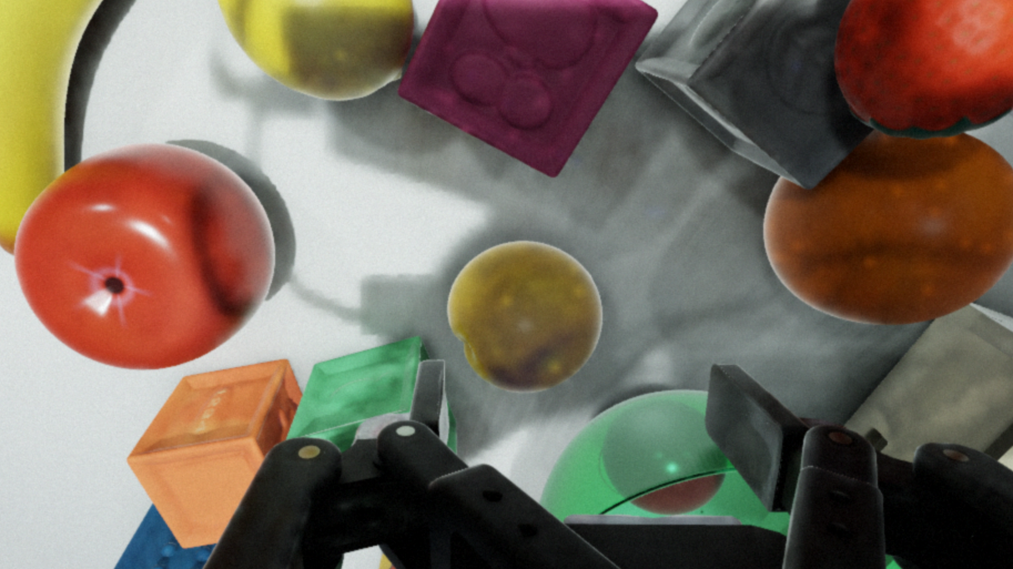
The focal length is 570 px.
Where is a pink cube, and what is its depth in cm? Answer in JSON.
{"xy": [538, 29], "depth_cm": 15.5}
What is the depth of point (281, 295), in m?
0.251
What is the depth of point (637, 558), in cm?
8.7
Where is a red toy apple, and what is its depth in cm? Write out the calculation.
Position in the image: (188, 283)
Edges: (82, 160), (209, 351)
Size in the image = sqrt((209 - 82)^2 + (351 - 160)^2) = 229 px
True size ≈ 6.9 cm
Depth = focal length * true size / size in the image = 570 * 6.9 / 229 = 17.2 cm
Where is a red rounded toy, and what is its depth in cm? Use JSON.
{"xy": [935, 74], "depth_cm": 12.5}
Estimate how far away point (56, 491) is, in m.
0.303
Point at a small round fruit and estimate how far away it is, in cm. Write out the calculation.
Position in the image: (518, 310)
Edges: (493, 247), (561, 383)
Size in the image = sqrt((561 - 493)^2 + (383 - 247)^2) = 152 px
True size ≈ 5.7 cm
Depth = focal length * true size / size in the image = 570 * 5.7 / 152 = 21.4 cm
